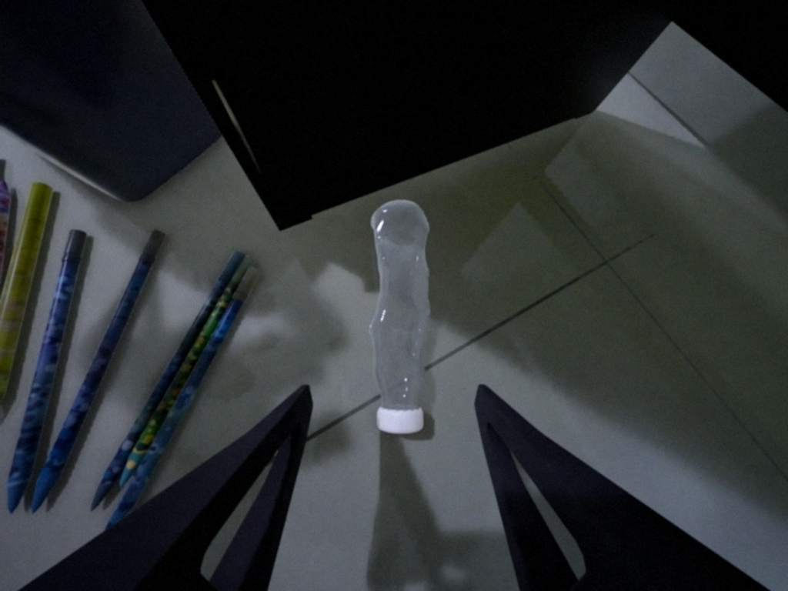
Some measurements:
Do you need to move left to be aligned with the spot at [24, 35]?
Yes
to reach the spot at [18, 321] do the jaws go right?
No
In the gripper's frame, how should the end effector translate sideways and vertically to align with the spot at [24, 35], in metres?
0.183 m left and 0.150 m up
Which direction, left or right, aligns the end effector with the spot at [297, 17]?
Left
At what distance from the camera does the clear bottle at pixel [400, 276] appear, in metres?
Roughly 0.164 m
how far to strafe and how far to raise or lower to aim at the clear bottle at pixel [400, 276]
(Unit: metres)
0.005 m right and 0.027 m up
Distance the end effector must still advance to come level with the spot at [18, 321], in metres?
Roughly 0.060 m
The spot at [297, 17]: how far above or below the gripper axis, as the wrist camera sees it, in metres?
0.148 m up
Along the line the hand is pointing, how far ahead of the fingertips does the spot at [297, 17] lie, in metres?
Roughly 0.065 m
